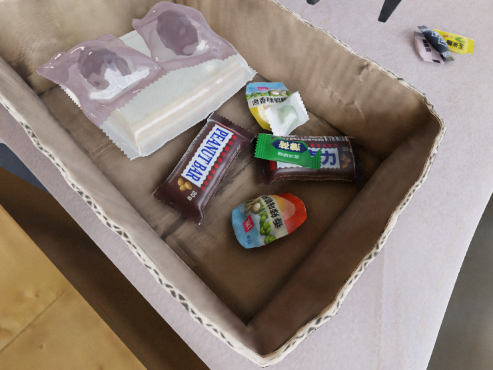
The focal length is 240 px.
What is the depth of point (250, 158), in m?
0.185
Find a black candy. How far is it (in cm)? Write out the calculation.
Position in the image: (435, 43)
Edge pixels: (422, 26), (453, 60)
Span in pixels = sqrt((453 - 422)^2 + (60 - 26)^2) = 46 px
True span ≈ 5.2 cm
Depth = focal length * true span / span in pixels = 240 * 5.2 / 46 = 27.1 cm
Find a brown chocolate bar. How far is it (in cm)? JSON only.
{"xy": [343, 151], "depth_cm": 17.4}
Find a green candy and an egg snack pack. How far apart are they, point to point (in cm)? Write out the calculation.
Green candy: pixel (266, 151), depth ≈ 16.8 cm
Egg snack pack: pixel (266, 211), depth ≈ 14.8 cm
Difference across the image ≈ 4.0 cm
Depth difference = 16.8 - 14.8 = 2.0 cm
Distance = sqrt(difference across the image^2 + depth difference^2) = sqrt(4.0^2 + 2.0^2) = 4.5 cm
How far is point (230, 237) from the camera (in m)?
0.158
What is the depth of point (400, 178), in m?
0.134
